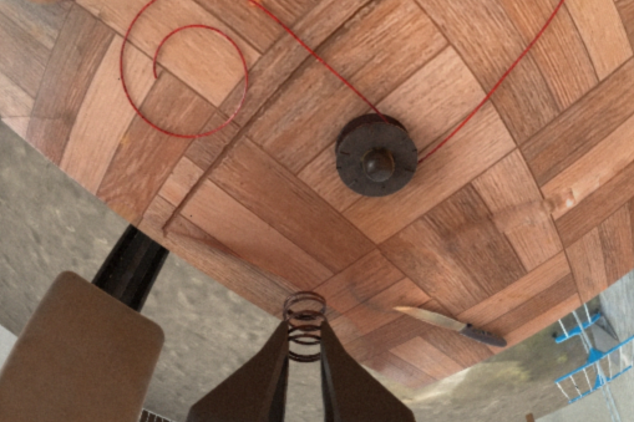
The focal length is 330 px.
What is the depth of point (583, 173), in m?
0.223
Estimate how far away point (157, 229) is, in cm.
28.9
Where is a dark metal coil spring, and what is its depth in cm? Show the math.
Pixel: (299, 316)
Edges: (282, 313), (326, 310)
Span in the image = √((326 − 282)² + (313 − 310)²) = 44 px
Physical span ≈ 2.2 cm
Distance = focal length × physical span ÷ span in the image = 330 × 2.2 ÷ 44 = 16.5 cm
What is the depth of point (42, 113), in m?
0.209
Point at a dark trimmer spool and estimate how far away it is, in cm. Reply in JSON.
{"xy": [385, 157], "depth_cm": 19.9}
